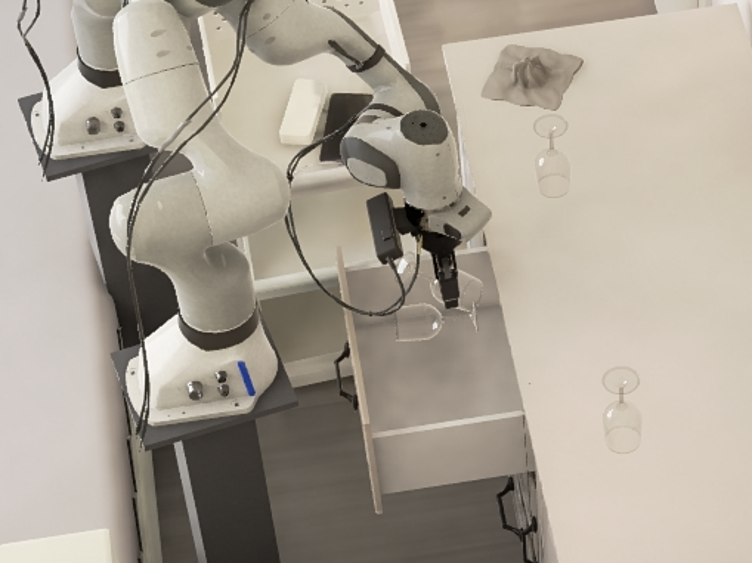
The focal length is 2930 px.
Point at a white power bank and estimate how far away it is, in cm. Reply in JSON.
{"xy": [308, 95], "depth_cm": 508.7}
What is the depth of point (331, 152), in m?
5.005
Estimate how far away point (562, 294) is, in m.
4.429
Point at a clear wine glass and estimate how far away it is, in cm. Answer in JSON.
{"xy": [624, 424], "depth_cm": 416.3}
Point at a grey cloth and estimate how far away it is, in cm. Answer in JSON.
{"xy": [537, 71], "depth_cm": 473.3}
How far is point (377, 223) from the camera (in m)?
4.359
